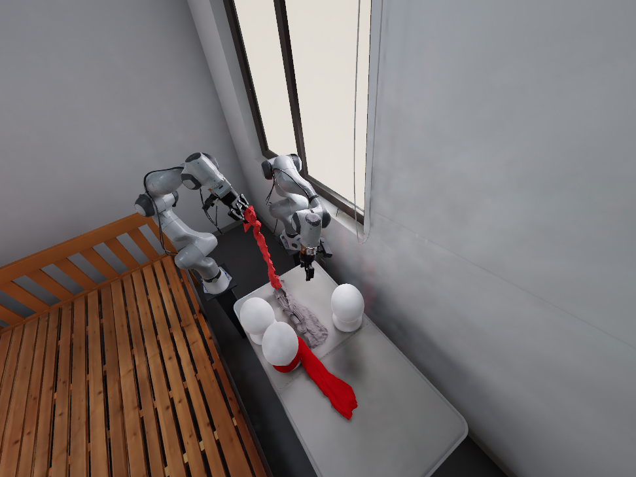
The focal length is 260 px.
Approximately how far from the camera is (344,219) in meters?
1.69

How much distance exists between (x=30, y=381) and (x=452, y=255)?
250.6 centimetres

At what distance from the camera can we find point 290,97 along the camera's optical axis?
1.63 meters

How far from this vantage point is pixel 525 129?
2.184 ft

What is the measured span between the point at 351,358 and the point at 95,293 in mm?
2054

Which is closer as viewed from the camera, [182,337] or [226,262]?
[182,337]

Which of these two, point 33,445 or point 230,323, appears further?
point 230,323

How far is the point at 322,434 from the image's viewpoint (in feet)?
3.59

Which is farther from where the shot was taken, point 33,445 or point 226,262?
point 226,262

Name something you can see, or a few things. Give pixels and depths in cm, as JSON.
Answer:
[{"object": "grey scarf", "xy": [314, 335], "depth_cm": 139.7}, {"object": "coral pink scarf", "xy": [273, 279], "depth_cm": 153.3}, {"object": "red scarf", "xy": [348, 401], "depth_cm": 116.3}]

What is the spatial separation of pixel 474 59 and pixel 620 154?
0.38 metres

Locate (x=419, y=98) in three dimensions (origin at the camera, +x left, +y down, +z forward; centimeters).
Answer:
(-32.2, -44.6, 85.4)

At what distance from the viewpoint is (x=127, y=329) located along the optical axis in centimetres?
178.7

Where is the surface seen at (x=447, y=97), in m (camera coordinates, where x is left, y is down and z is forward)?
(-0.378, -0.409, 0.781)

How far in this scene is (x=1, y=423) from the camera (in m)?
1.43

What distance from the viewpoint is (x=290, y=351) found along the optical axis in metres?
1.12

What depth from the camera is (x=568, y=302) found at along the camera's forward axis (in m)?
0.78

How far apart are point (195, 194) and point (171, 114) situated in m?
0.78
